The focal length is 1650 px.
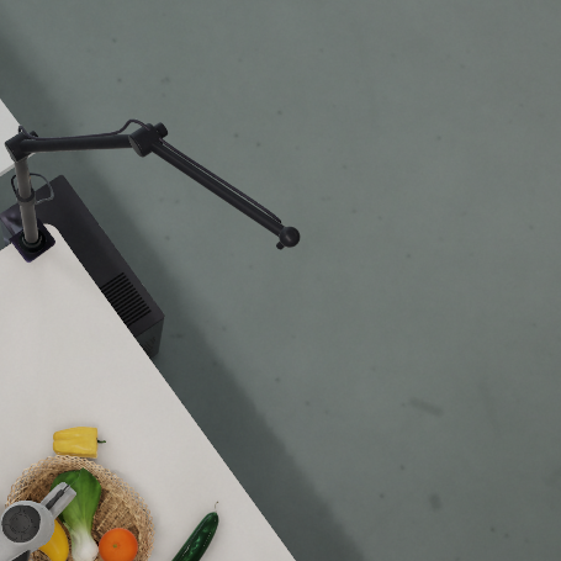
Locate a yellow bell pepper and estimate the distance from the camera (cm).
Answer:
(73,446), 331.6 cm

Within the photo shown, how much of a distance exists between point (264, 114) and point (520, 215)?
73.6cm

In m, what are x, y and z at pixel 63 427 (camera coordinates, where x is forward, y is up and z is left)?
(3.377, -0.300, 0.444)

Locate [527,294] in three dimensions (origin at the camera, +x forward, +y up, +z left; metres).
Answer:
(4.340, -0.036, -0.650)

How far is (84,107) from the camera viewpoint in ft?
14.230

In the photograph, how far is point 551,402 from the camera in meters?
4.275

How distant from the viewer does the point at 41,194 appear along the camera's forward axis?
12.577 feet

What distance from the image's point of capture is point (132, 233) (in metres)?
4.268

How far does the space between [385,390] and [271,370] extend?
29.7cm

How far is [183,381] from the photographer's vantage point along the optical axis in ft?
13.737

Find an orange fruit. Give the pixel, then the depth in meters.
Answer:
(116, 543), 3.256 meters

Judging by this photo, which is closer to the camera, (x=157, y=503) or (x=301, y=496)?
(x=157, y=503)

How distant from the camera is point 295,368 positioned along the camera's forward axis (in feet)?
13.866

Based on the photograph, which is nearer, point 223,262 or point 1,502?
point 1,502

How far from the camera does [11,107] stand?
14.162 feet

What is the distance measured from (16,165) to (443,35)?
1863 millimetres

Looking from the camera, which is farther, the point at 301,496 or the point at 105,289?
the point at 301,496

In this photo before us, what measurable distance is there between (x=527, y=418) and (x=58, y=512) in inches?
59.29

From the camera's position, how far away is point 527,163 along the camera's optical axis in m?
4.431
